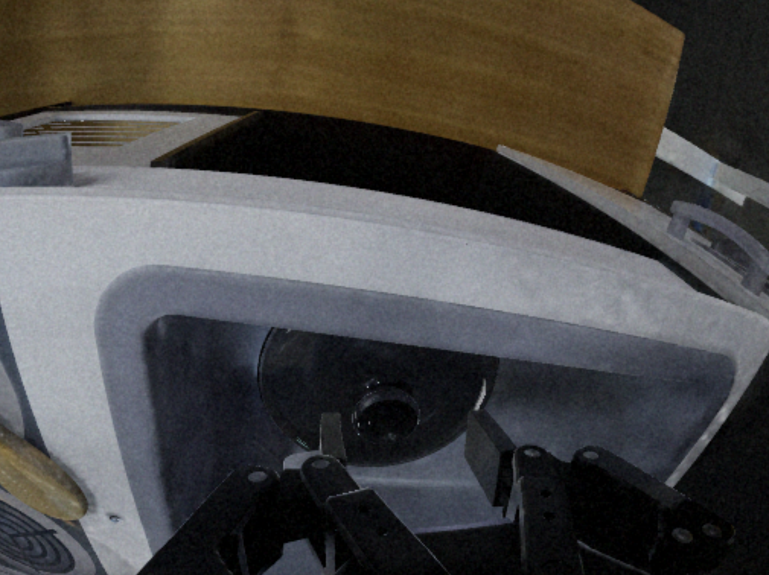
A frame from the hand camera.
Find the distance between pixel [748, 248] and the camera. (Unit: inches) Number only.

6.4

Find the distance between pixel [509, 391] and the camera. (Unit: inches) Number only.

9.0

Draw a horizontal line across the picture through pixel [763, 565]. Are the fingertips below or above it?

above

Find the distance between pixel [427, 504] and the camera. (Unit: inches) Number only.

10.2

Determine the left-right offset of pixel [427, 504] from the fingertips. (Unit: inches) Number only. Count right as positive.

+1.3

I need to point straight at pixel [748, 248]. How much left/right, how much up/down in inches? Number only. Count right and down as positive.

[+8.2, -3.4]

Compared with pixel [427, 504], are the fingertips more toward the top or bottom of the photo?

top

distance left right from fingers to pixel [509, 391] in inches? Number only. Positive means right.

+2.8

